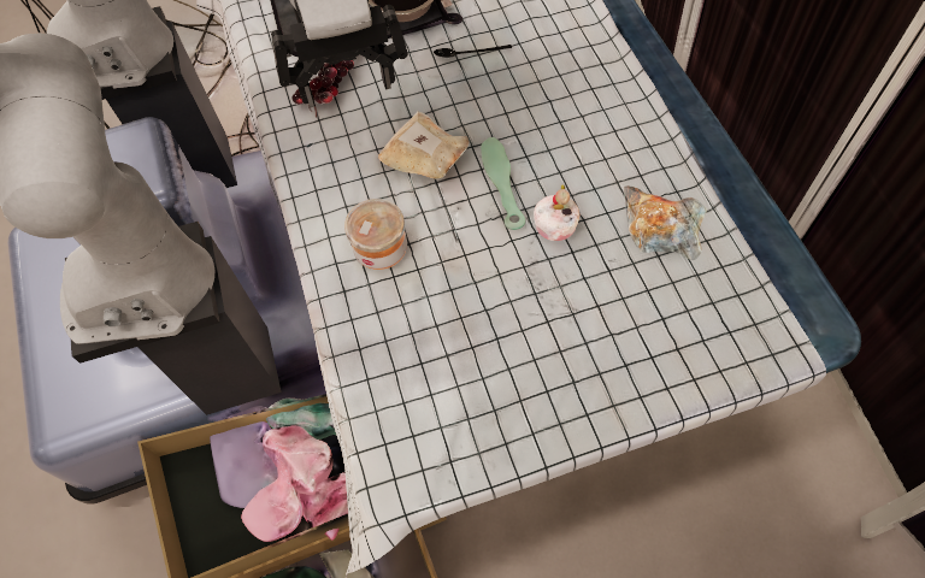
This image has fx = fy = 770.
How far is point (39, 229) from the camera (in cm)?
77.9
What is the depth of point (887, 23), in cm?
116.9
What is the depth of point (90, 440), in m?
1.400
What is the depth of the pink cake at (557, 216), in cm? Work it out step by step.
True span ≈ 6.9 cm
Edges: (537, 231), (575, 204)
Span in pixels = √((575 - 537)² + (231 - 204)²) = 47 px
Depth = focal length × true span / span in pixels = 770 × 6.9 / 47 = 113.0 cm
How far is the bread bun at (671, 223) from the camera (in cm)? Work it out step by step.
True span ≈ 10.8 cm
Edges: (626, 217), (699, 228)
Span in pixels = √((699 - 626)² + (228 - 217)²) = 74 px
Depth = focal length × true span / span in pixels = 770 × 10.8 / 74 = 112.4 cm
